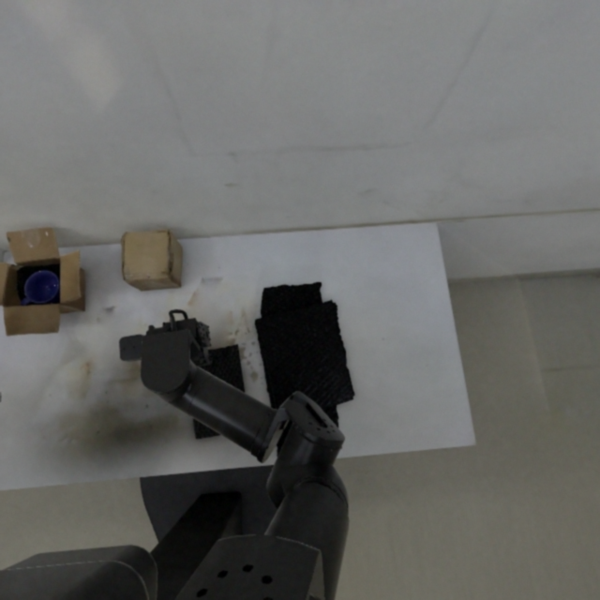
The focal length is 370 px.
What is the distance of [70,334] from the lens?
95.6 centimetres

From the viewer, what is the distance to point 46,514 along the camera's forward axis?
1499 mm

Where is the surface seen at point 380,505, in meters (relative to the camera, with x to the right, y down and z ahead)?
(0.334, 0.857, 1.538)

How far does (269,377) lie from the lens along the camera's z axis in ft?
3.06

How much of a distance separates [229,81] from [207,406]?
0.48 m

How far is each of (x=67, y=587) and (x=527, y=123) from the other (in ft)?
2.92

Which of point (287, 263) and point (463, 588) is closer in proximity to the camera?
point (287, 263)

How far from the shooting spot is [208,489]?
1.29 m

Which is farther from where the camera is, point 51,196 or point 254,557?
point 51,196

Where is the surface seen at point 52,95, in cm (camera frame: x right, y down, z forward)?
(-35.1, -29.1, 52.5)

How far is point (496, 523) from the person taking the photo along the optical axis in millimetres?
1533

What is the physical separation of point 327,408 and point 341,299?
0.28 meters

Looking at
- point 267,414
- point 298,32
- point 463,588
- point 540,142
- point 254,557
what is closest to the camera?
point 254,557

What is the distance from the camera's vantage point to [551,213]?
1.07 metres

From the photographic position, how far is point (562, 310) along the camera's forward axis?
1.76 meters

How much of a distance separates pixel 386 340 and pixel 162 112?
71.8 cm

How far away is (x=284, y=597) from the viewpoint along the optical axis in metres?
0.24
